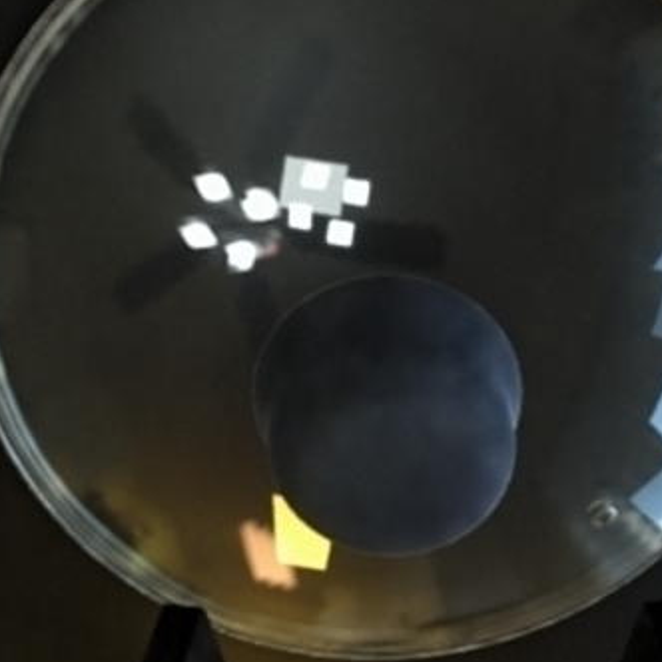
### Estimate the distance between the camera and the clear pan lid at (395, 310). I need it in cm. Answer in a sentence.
The camera sees the clear pan lid at (395, 310) at a depth of 11.9 cm.

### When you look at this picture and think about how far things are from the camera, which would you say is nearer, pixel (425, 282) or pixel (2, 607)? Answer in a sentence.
In the depth comparison of pixel (425, 282) and pixel (2, 607), the closer one is pixel (425, 282).

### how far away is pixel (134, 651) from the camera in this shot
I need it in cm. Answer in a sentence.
The distance between the lens and pixel (134, 651) is 23.9 cm.

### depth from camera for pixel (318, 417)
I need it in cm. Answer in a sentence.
The range from the camera to pixel (318, 417) is 10.8 cm.

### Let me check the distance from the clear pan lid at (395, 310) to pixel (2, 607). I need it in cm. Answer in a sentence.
The direct distance between the clear pan lid at (395, 310) and pixel (2, 607) works out to 25.5 cm.

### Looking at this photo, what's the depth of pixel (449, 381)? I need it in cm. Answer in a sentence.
Pixel (449, 381) appears at a camera distance of 10.6 cm.

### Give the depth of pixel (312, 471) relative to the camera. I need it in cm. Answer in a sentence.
Looking through the camera, pixel (312, 471) is about 11.1 cm away.

